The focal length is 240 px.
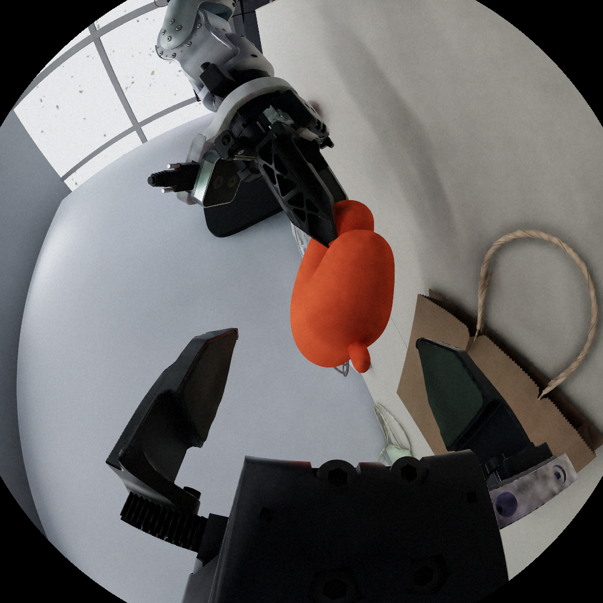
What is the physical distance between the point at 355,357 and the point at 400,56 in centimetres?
22.1

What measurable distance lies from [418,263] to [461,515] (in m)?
0.249

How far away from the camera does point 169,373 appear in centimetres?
6.0

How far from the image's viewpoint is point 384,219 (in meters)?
0.262

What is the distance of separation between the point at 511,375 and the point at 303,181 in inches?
7.65

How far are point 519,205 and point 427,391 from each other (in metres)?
0.123

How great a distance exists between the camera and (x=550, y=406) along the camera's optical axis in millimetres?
84

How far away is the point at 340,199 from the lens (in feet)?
0.512

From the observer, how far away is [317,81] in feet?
0.752

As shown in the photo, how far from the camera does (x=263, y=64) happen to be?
10.9 centimetres

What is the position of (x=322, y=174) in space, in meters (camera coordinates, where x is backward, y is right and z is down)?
(-0.152, 0.015, -0.089)

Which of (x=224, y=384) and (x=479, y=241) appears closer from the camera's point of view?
(x=224, y=384)

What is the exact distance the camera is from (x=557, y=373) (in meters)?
0.090

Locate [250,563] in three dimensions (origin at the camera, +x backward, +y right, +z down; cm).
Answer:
(-1.3, -0.5, 2.7)

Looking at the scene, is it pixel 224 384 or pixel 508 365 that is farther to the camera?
pixel 508 365

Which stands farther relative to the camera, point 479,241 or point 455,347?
point 479,241

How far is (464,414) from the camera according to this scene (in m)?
0.060
